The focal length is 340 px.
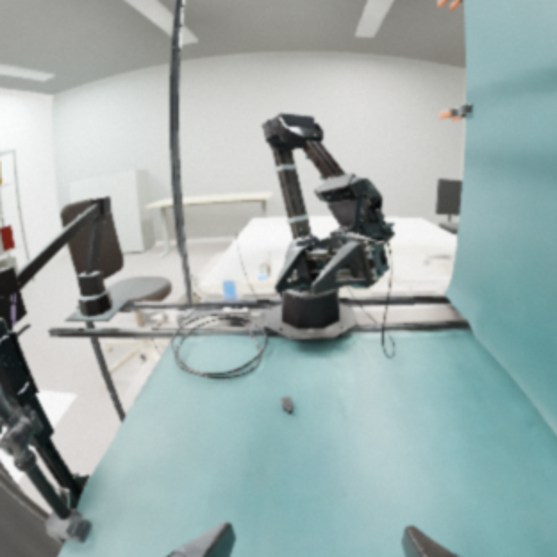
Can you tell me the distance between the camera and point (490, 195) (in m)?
0.636

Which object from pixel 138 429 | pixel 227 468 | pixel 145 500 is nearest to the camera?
pixel 145 500

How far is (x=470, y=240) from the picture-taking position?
2.441 ft

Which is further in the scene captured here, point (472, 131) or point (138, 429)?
point (472, 131)

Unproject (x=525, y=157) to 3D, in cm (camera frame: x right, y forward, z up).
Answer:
(45.4, 48.8, 24.2)

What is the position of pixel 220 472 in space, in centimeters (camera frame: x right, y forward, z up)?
(-8.6, 39.7, -25.5)

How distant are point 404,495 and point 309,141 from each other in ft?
2.024

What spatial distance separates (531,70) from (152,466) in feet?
3.009

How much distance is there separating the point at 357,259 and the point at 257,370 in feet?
1.039

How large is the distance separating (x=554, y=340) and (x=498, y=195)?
33.6 cm

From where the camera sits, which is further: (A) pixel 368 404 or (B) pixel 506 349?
(B) pixel 506 349

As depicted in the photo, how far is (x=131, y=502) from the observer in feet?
1.123

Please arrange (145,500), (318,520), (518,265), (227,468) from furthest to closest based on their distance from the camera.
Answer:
(518,265) > (227,468) > (145,500) > (318,520)

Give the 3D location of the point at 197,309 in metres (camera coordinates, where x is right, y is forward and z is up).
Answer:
(-0.223, 0.906, -0.082)

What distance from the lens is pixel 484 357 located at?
592 mm

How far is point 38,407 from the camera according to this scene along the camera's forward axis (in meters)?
0.308

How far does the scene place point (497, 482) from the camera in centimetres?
31.4

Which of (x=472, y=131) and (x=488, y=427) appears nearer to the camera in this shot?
(x=488, y=427)

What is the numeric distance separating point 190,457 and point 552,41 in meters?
0.890

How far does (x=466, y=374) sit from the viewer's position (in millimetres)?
550

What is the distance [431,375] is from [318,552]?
1.295ft

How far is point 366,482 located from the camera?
0.361 metres

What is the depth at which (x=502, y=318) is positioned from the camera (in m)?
0.593
